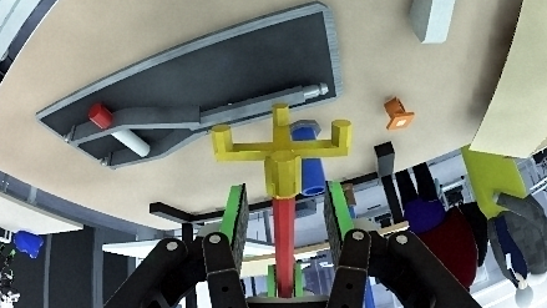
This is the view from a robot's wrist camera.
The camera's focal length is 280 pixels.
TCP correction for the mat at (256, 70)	Left 2.6 centimetres and up 5.2 centimetres
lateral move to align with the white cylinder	Left 17.2 centimetres
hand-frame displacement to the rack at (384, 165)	Right 17.7 centimetres, down 13.6 centimetres and forward 26.2 centimetres
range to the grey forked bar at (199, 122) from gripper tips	14.5 centimetres
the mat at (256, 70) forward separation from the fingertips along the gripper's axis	11.8 centimetres
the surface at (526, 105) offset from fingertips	Right 32.6 centimetres, up 2.2 centimetres and forward 12.6 centimetres
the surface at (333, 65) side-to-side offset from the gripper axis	Right 4.7 centimetres
